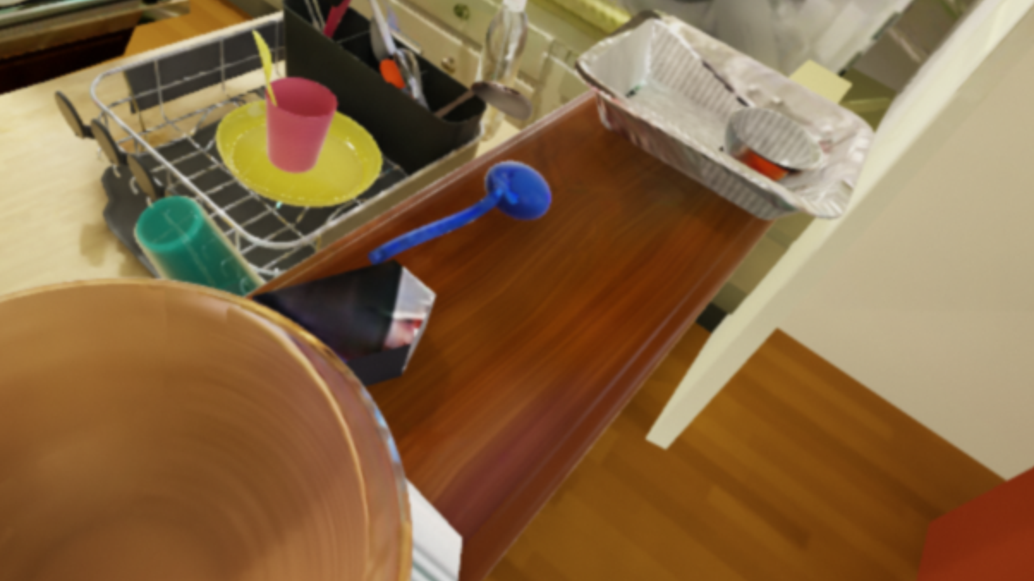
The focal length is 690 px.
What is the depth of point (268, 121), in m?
0.74
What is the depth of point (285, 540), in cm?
40.3
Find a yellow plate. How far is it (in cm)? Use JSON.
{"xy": [351, 174], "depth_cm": 81.4}
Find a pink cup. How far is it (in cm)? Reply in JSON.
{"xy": [296, 150], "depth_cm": 75.1}
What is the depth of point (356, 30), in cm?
91.3
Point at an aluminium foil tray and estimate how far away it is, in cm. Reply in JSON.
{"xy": [656, 97], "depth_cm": 93.1}
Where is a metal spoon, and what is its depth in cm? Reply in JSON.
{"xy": [519, 102], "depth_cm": 78.6}
